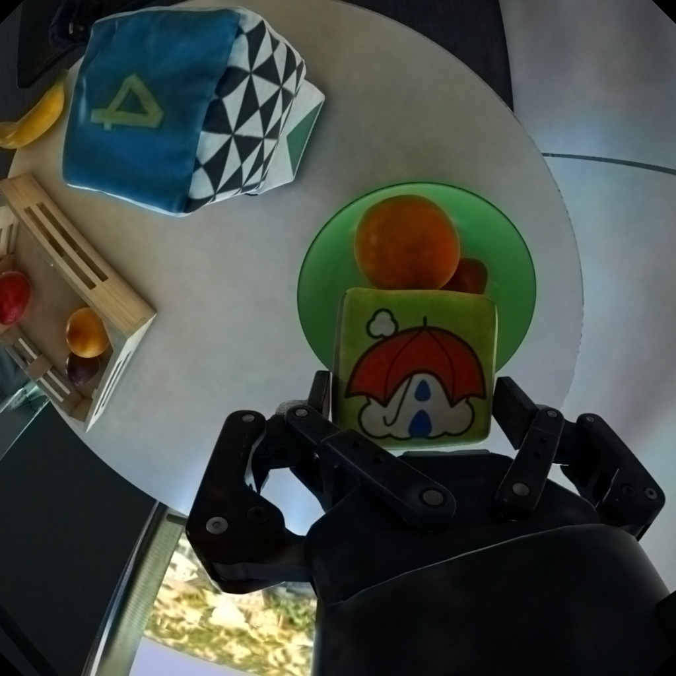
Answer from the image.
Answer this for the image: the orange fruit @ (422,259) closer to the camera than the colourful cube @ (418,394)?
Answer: no
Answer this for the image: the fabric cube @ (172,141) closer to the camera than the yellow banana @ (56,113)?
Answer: yes
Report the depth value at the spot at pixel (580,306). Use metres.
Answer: That's 0.253 m.
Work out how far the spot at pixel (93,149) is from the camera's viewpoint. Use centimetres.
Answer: 8.2 cm.
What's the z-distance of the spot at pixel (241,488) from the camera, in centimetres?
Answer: The depth is 7.4 cm.
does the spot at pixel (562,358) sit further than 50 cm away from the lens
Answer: no
